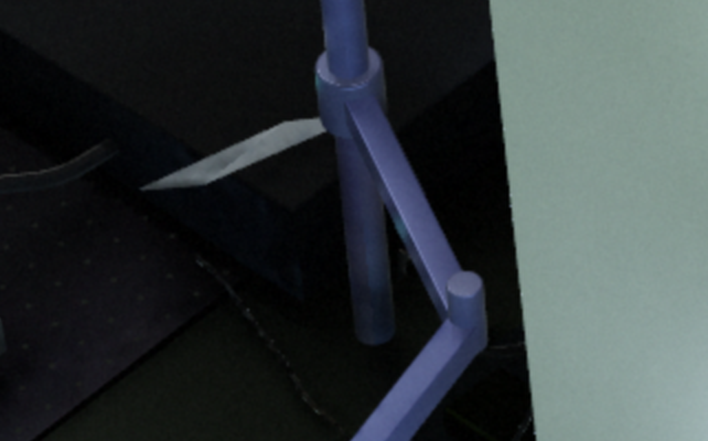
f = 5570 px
Is the point at (190, 49) nearer than 800 cm to the camera or not? Format: JSON
Answer:
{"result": true}
Is the point at (462, 186) nearer than 800 cm to the camera or not? Format: JSON
Answer:
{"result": true}
Is the point at (340, 413) nearer than 700 cm to the camera or not? Format: JSON
Answer:
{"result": true}
Is the point at (164, 402) nearer than 900 cm to the camera or not? Format: JSON
Answer:
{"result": true}
Is the point at (223, 274) nearer than 210 cm to the camera or not? Format: JSON
Answer:
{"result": false}
